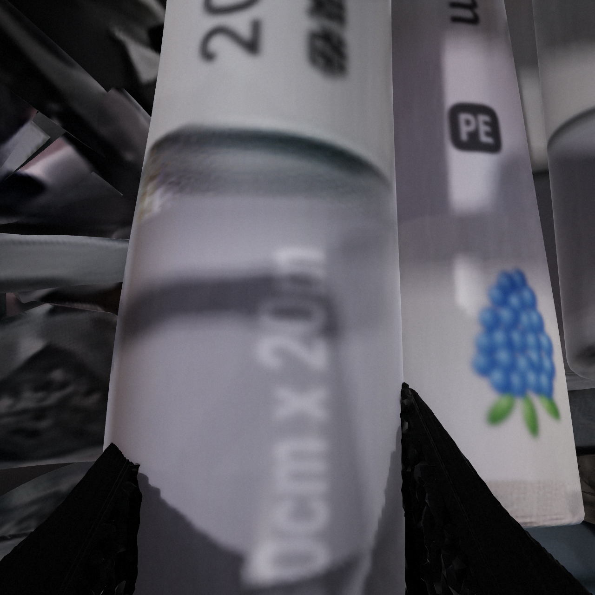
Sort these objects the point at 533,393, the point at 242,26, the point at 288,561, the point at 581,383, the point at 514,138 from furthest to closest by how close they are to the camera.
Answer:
the point at 581,383, the point at 514,138, the point at 533,393, the point at 242,26, the point at 288,561

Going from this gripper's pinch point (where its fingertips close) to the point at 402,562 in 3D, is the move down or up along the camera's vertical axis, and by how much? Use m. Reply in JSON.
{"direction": "down", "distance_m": 0.020}

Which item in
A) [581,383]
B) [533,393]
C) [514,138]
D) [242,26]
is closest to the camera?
[242,26]

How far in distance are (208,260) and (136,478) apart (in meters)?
0.031

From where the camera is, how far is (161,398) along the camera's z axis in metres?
0.081

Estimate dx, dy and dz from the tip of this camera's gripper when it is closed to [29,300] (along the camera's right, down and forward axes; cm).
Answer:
(-5.8, -1.9, 2.6)

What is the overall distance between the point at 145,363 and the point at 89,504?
0.020 metres

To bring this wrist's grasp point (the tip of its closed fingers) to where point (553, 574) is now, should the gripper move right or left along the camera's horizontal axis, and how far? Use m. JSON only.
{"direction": "right", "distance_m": 0.029}

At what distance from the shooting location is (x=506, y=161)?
0.584ft

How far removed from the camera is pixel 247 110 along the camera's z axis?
92 millimetres

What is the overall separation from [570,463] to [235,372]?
4.52 inches

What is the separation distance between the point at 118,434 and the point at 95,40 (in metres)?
0.111

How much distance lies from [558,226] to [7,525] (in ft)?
0.643

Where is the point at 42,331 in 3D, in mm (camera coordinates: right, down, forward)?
(-56, 7, 130)

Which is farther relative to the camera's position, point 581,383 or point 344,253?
point 581,383

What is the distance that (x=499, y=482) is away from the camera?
0.146m

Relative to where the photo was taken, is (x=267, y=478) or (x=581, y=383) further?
(x=581, y=383)

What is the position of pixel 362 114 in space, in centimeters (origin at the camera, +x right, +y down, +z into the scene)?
(1.1, -3.1, 10.0)

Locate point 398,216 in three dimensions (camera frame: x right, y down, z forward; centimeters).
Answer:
(3.0, -2.4, 17.8)

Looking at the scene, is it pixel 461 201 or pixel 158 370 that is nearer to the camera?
pixel 158 370

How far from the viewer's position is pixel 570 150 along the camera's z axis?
20.3cm

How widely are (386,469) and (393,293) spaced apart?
0.028 meters

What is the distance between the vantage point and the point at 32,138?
128mm

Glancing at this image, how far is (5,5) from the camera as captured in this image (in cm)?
10.8

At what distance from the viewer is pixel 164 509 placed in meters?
0.077

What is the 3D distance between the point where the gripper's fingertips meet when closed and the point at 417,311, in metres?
0.070

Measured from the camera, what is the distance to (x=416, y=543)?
0.081 m
